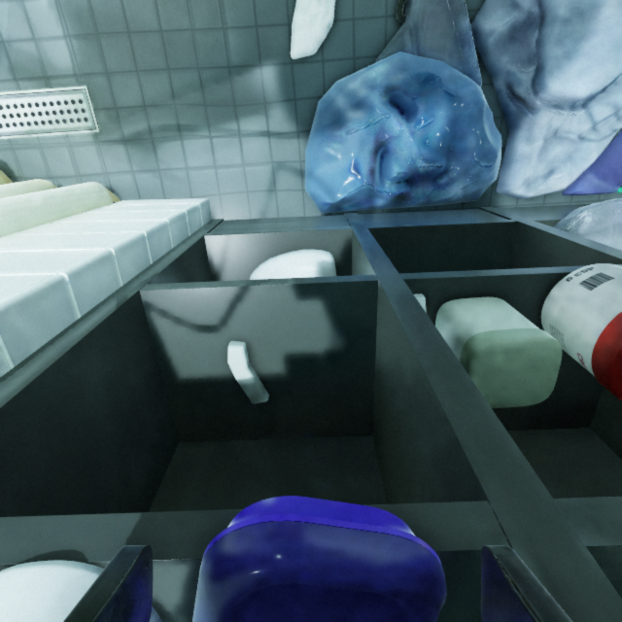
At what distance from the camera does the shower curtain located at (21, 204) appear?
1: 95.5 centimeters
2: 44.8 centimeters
2: 44.8 centimeters
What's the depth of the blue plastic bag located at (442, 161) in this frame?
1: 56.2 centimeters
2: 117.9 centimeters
1: 56.2 centimeters
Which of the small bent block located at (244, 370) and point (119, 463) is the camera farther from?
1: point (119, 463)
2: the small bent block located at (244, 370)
2: the small bent block located at (244, 370)
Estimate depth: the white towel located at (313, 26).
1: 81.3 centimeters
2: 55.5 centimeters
2: 55.5 centimeters
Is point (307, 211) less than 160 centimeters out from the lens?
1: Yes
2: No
1: Yes
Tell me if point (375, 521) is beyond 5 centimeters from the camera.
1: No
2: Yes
2: Yes
